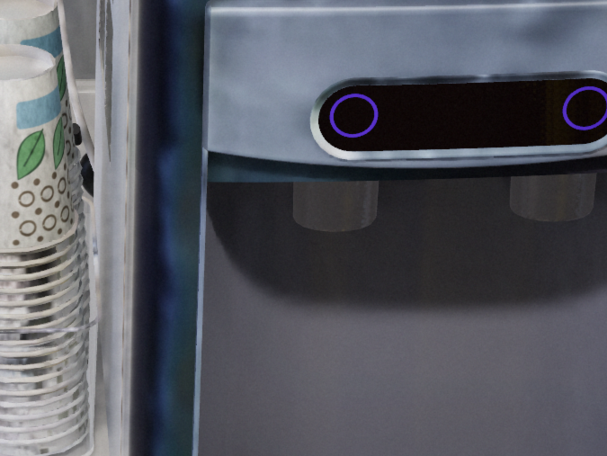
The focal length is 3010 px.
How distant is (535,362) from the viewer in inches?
72.45

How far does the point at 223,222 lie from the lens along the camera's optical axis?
68.18 inches

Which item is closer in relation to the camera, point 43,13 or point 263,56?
point 263,56

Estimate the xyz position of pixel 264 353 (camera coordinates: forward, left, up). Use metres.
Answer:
(1.807, 0.023, -0.075)

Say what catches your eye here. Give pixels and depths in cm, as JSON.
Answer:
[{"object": "clear plastic holder", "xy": [42, 383], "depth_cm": 197.1}]

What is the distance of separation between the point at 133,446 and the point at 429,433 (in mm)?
199

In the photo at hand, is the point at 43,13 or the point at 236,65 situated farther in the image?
the point at 43,13

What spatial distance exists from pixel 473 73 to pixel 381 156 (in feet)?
0.226

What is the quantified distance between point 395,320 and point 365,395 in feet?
0.176

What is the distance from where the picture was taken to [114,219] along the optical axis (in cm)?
192.7

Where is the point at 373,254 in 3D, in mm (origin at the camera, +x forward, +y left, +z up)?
(1796, -42, -16)

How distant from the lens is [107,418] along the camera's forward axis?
2043 mm

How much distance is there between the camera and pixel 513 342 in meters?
1.833

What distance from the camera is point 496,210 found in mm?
1792

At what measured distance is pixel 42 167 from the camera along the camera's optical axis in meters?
1.915

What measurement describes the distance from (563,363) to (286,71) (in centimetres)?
31.0

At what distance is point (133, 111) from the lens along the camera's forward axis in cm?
170.6

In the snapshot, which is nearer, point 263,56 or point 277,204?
point 263,56
